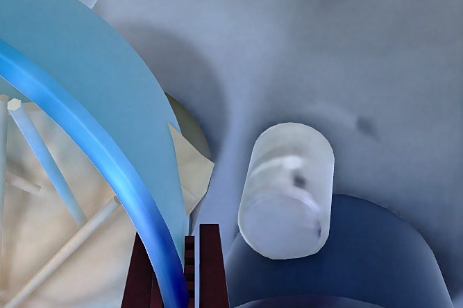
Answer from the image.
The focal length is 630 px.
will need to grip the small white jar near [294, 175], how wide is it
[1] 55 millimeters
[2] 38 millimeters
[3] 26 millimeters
[2] 38 millimeters
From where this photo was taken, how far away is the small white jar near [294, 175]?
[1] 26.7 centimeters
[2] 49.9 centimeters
[1] 26.7 centimeters
